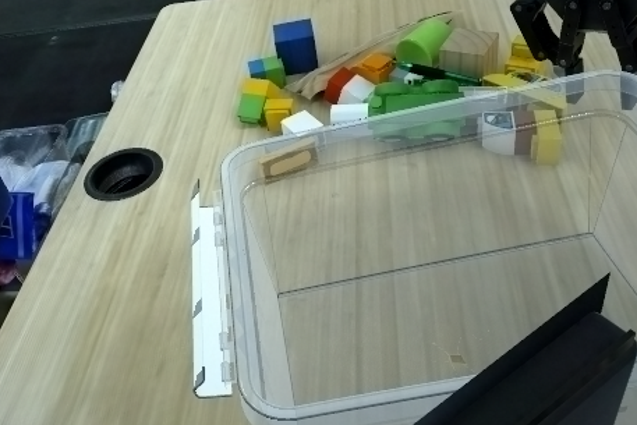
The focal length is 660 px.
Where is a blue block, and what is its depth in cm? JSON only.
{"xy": [301, 46], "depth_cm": 84.2}
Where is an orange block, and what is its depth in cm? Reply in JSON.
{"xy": [370, 70], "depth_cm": 76.7}
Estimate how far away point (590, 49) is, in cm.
78.1
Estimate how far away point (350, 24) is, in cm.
94.7
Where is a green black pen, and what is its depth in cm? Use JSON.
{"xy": [418, 70], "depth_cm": 73.2}
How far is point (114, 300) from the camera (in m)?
0.616
